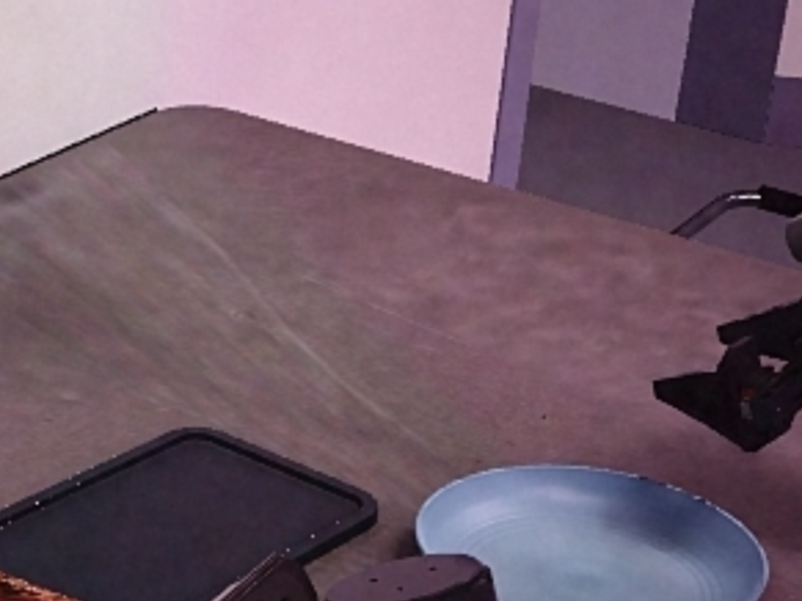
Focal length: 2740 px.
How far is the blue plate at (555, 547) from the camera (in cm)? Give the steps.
True size ≈ 20.0 cm
Opposite edges: (416, 534), (765, 584)
Size in the image = sqrt((765 - 416)^2 + (584 - 534)^2) = 353 px
Depth = focal length * true size / size in the image = 2740 * 20.0 / 353 = 155.2 cm
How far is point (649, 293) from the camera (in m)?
1.989
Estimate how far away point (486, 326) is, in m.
1.919
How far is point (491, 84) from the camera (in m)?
2.809
